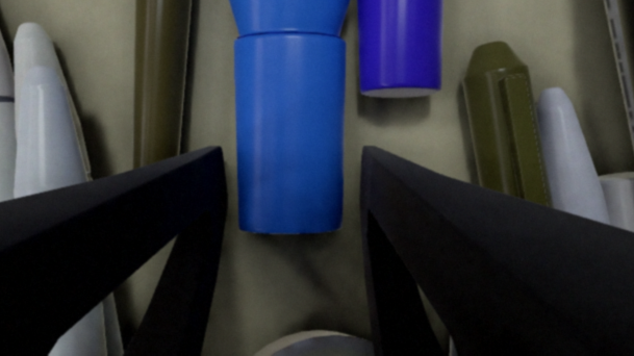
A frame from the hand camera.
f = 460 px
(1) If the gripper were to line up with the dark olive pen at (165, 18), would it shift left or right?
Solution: Left.
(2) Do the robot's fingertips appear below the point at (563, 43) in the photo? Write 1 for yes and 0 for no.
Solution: 1.
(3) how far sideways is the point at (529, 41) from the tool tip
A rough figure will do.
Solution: I'd say 5 cm to the right.
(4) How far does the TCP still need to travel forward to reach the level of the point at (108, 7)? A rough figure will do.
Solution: Looks like 2 cm.
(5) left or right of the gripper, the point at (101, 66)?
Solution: My answer: left.
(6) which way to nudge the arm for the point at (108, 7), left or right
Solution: Confirmed: left.
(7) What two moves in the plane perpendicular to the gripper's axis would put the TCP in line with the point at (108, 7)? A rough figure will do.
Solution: Move 4 cm to the left and 3 cm up.
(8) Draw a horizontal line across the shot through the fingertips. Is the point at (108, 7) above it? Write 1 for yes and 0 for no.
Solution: 1.
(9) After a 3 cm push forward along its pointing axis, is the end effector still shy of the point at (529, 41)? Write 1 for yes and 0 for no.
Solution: 0
